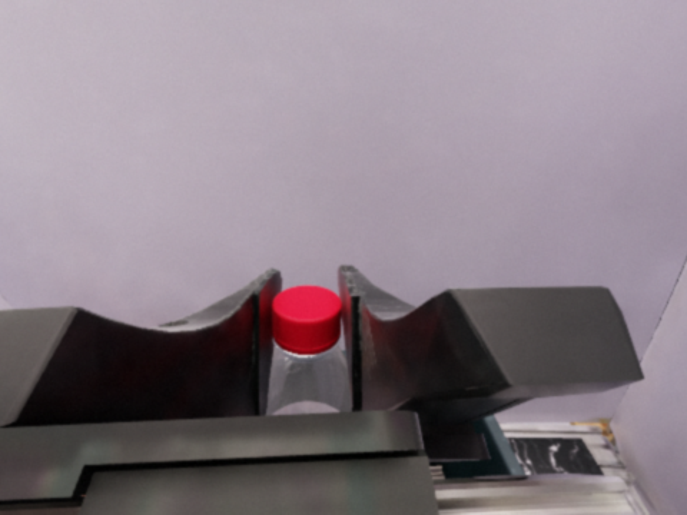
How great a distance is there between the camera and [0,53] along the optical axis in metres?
0.33

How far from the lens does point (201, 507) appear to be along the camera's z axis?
0.02 m

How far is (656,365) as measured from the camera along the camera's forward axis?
455mm

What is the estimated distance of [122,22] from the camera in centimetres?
30.8

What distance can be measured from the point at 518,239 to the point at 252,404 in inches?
16.83

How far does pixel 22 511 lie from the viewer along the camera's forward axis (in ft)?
0.08

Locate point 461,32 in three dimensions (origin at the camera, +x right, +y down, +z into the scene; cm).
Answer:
(12.4, -24.0, 30.1)

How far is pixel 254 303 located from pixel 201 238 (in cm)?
40.3

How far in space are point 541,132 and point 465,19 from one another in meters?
0.15

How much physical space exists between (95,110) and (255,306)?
45.0cm

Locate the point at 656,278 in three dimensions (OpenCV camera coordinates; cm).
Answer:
(43.9, 3.0, 41.2)

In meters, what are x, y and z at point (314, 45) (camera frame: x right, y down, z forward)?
(-0.036, -0.244, 0.315)

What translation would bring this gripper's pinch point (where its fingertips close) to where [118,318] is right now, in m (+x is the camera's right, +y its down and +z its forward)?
(-0.446, 0.124, 0.401)

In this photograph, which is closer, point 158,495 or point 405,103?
point 158,495

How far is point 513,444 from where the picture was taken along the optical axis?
554mm

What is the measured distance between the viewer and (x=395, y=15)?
0.30 m

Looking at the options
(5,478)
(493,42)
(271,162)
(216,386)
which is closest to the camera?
(5,478)

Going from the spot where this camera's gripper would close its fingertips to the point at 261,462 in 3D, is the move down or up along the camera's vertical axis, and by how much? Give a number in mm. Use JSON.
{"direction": "down", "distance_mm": 16}

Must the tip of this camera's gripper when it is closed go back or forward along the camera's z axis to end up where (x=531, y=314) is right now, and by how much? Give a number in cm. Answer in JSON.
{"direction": "back", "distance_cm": 10.6}

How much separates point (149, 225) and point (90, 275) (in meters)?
0.19

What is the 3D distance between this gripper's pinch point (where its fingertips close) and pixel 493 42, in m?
0.33

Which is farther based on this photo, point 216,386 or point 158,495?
point 216,386

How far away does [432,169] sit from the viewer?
14.83 inches

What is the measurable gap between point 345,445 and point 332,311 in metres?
0.09

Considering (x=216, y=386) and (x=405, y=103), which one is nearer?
(x=216, y=386)

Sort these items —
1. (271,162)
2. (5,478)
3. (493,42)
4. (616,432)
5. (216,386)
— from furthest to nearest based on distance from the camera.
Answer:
(616,432) > (271,162) > (493,42) > (216,386) > (5,478)

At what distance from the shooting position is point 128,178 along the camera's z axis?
1.307 feet
